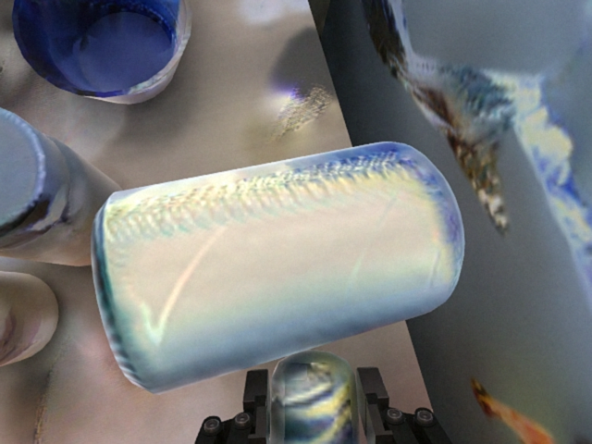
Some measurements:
**I want to know how far the surface at (4, 178) is from the camera. In centimetres, please. Round it.**
16 centimeters

**I want to know how far the surface at (208, 207) is from the camera. In centimetres, please. Round it.**
13 centimeters

**I want to know how far the surface at (315, 252) is from the camera. In centimetres, please. Round it.**
13 centimeters

**I want to know how far the surface at (331, 268) is from the camera. In centimetres, please. Round it.**
13 centimeters

**I want to know how far the surface at (306, 370) is from the camera. In centimetres, please. Round it.**
16 centimeters

**I want to know how far the surface at (198, 184) is from the camera. In centimetres, please. Round it.**
14 centimeters

